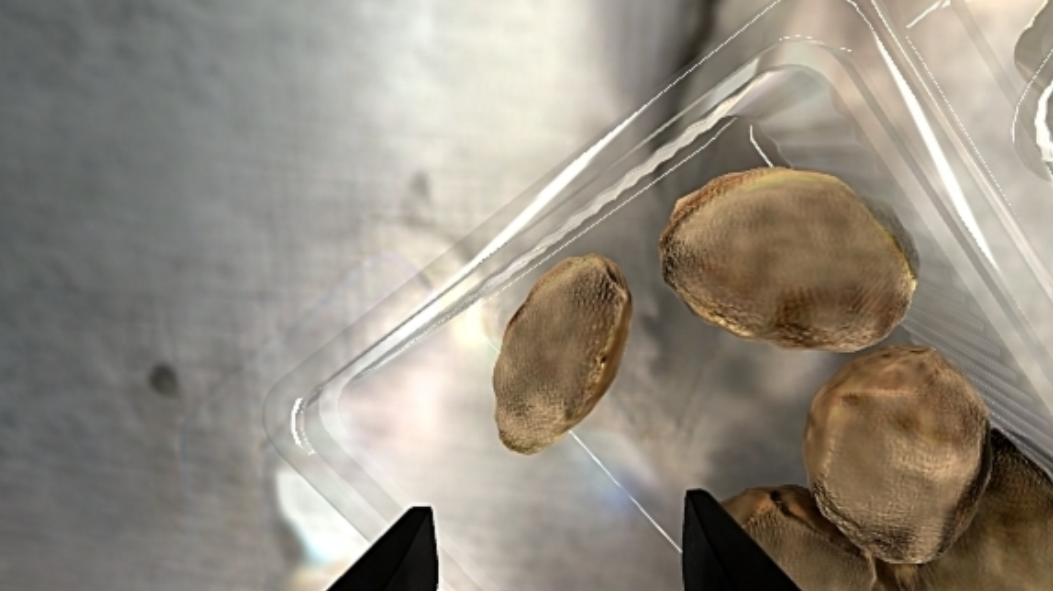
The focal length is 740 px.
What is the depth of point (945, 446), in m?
0.144
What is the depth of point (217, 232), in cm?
17.3
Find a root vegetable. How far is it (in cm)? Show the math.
Position in the image: (569, 364)
Edge pixels: (510, 320), (607, 389)
Span in the image = √((607 - 510)² + (389 - 320)²) = 119 px
Physical span ≈ 2.4 cm
Distance = focal length × physical span / span in the image = 740 × 2.4 / 119 = 14.9 cm
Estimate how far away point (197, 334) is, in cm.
18.2
